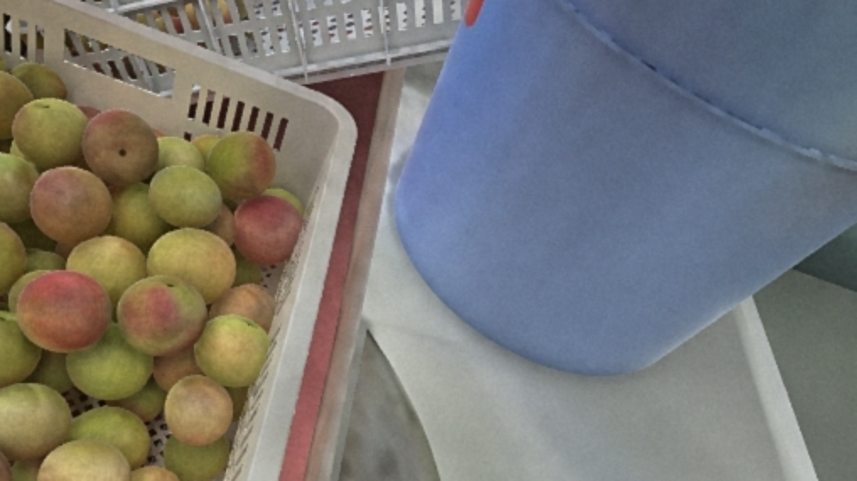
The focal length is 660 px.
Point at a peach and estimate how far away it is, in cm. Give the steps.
Location: (71, 193)
Endpoints: (71, 167), (71, 243)
Size in pixels = 243 - 167 = 76 px
True size ≈ 5.3 cm
Distance = focal length × true size / size in pixels = 660 × 5.3 / 76 = 46.0 cm
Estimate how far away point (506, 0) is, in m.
0.360
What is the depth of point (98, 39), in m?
0.556
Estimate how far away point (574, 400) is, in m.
0.462
